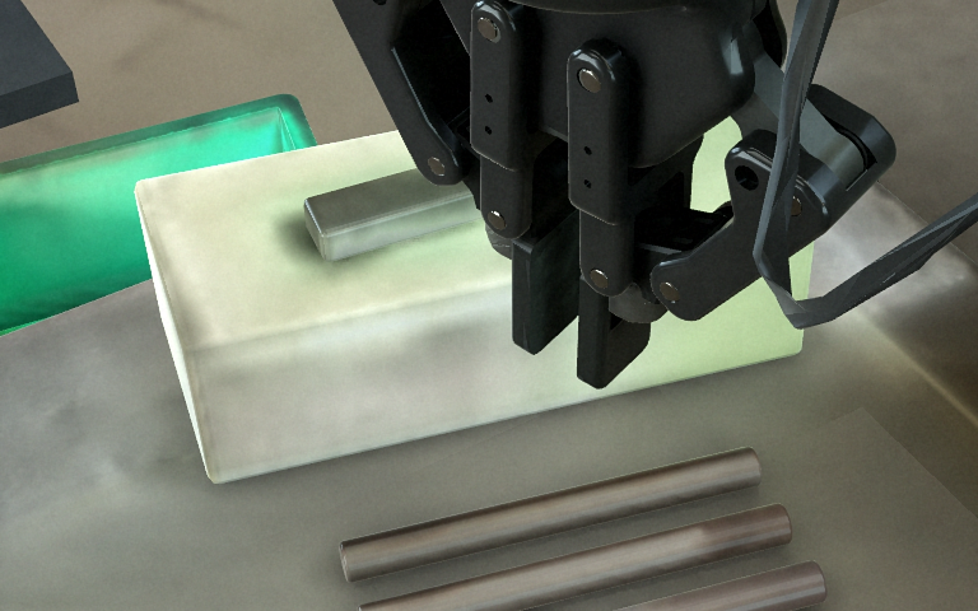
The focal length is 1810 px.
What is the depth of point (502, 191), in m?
0.403
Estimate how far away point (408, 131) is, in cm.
41.3
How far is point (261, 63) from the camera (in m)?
1.934
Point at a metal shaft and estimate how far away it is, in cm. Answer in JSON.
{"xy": [525, 588], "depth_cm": 49.8}
